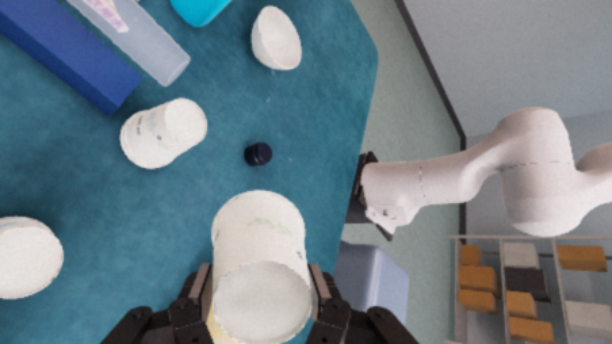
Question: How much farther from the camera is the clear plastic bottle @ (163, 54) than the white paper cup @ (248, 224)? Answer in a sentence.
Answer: It's 17 cm farther away.

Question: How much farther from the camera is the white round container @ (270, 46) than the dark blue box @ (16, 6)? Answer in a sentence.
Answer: It's 35 cm farther away.

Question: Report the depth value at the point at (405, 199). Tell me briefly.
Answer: About 77 cm.

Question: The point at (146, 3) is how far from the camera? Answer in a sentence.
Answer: That's 40 cm.

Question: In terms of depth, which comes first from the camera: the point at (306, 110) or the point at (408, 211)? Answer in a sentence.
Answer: It looks like the point at (306, 110) is nearer.

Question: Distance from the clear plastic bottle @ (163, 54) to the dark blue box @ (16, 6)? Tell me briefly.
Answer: 14 cm or so.

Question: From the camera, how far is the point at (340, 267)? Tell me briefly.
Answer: Approximately 82 cm.

